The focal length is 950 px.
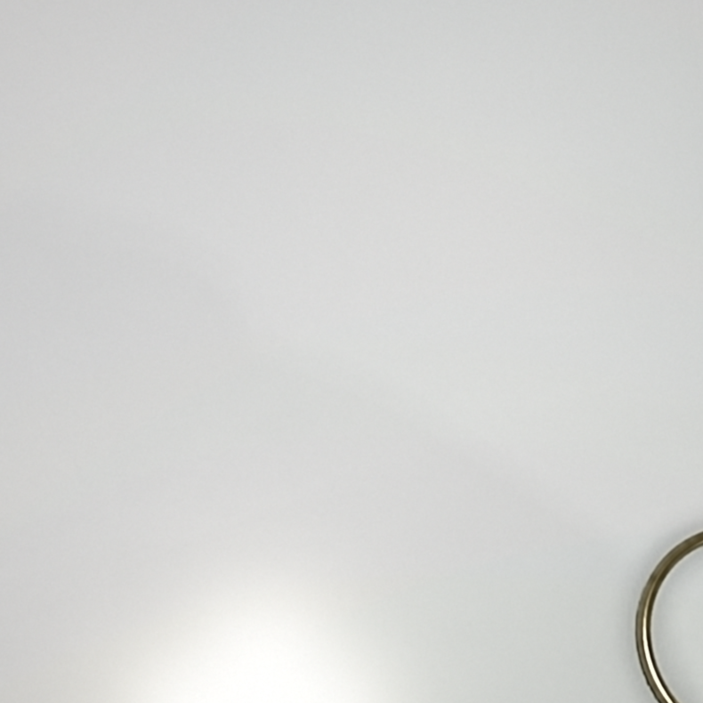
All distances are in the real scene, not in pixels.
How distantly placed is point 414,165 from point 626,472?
0.07 meters

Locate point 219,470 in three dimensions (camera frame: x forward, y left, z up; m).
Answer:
(0.171, 0.024, -0.021)

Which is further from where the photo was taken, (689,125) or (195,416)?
(689,125)

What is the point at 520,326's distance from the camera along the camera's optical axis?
182 mm

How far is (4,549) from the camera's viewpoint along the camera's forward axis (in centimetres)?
16.6

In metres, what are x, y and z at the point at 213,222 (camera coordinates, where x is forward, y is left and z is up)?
(0.190, 0.027, 0.025)

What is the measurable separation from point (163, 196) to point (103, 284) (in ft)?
0.07

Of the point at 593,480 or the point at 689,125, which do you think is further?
the point at 689,125

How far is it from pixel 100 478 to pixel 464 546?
66 mm

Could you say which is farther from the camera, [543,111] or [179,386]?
[543,111]

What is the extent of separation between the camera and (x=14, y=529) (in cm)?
16.8

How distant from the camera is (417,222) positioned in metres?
0.19

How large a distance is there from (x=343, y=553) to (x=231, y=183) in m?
0.08

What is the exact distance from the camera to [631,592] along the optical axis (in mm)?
162

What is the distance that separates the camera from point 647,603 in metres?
0.16

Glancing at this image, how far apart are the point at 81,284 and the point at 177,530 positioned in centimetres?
5.2

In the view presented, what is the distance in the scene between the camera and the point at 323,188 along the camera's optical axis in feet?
0.63

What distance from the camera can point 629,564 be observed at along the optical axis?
164 millimetres

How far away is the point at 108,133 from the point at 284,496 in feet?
0.27

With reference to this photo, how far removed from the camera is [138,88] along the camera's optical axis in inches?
7.95

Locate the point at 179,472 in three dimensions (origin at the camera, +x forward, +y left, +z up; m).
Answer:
(0.171, 0.031, -0.022)
